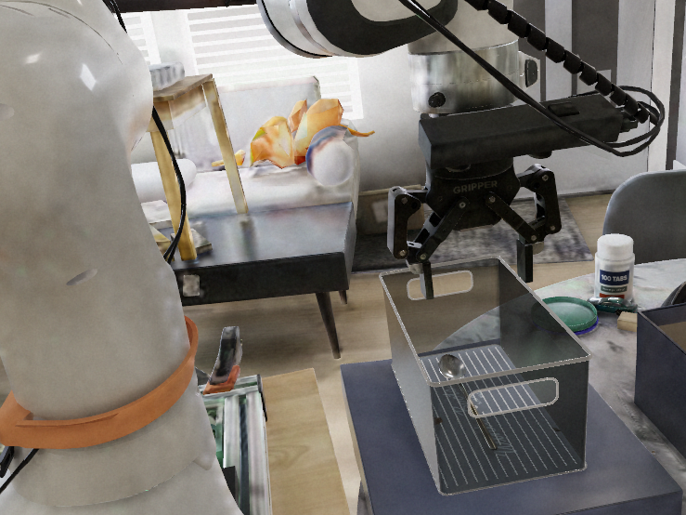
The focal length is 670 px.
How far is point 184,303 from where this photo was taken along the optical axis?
226.3 cm

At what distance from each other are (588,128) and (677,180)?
1011 millimetres

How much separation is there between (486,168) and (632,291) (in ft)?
1.80

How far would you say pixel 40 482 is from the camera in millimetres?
406

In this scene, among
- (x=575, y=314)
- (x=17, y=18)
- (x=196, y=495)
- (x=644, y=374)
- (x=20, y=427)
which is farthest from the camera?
(x=575, y=314)

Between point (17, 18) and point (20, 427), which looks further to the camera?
point (20, 427)

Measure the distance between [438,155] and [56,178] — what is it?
270 millimetres

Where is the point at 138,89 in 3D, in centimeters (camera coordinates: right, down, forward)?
(-12.0, -9.8, 39.4)

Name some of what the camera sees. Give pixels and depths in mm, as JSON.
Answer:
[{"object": "teaspoon", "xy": [456, 366], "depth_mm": 809}, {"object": "white bottle", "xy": [615, 267], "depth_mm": 957}, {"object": "grey storage container", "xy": [524, 339], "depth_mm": 755}, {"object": "wooden table", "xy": [182, 98], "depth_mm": 2206}]

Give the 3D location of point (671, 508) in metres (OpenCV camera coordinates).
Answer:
(0.291, 0.222, 0.598)

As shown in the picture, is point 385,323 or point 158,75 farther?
point 385,323

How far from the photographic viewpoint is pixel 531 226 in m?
0.61

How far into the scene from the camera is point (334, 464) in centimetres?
64.9

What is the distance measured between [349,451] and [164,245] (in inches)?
36.49

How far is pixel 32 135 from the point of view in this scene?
267mm

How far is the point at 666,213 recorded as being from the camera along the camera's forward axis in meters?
1.40

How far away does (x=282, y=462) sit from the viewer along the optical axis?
0.66 m

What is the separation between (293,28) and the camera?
1.718 ft
